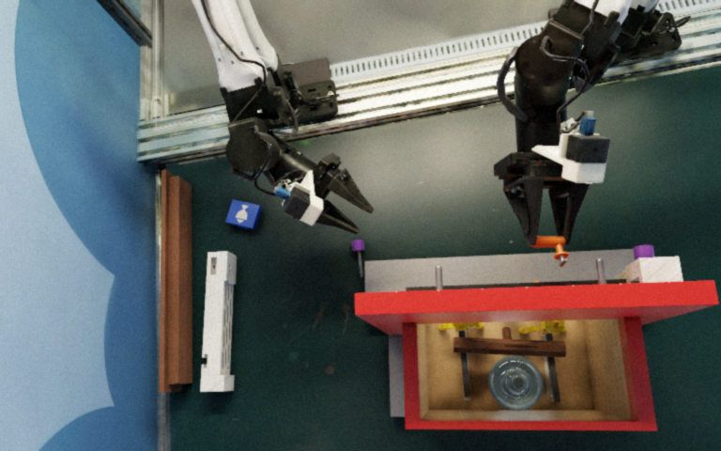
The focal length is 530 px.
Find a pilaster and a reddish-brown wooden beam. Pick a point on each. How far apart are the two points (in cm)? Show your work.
Pilaster: pixel (220, 375), depth: about 88.6 cm
Reddish-brown wooden beam: pixel (177, 307), depth: about 92.1 cm
Gap in the image plane: about 13.5 cm
Depth gap = 92.1 - 88.6 = 3.5 cm
Distance = sqrt(gap in the image plane^2 + depth gap^2) = sqrt(13.5^2 + 3.5^2) = 13.9 cm
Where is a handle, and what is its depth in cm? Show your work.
Position in the image: (558, 241)
Opposite edges: (538, 235), (567, 255)
Apparent size = sqrt((567 - 538)^2 + (255 - 235)^2) = 35 px
True size: about 3.8 cm
Depth = focal length * true size / apparent size = 530 * 3.8 / 35 = 57.5 cm
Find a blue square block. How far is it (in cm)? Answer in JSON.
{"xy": [241, 217], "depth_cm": 97.8}
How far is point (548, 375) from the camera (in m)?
0.808
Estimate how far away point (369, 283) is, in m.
0.894
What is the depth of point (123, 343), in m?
0.928
